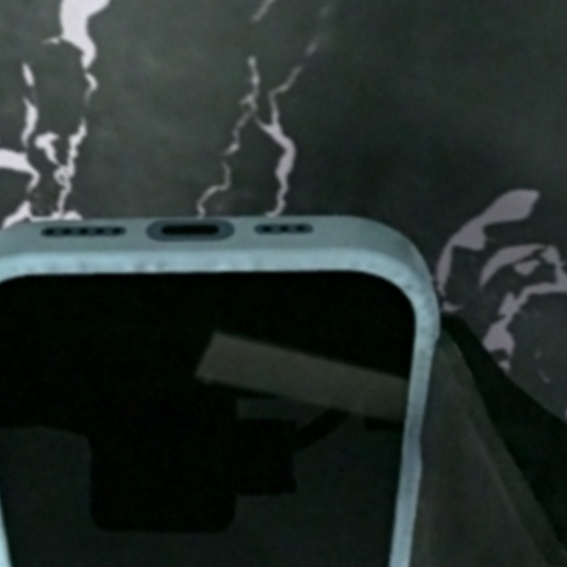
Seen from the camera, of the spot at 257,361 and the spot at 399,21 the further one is the spot at 399,21.
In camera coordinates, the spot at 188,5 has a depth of 0.236 m.
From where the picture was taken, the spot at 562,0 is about 0.224 m away.
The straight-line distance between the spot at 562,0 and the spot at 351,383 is 0.097 m.
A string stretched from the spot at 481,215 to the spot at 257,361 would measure 0.102 m.
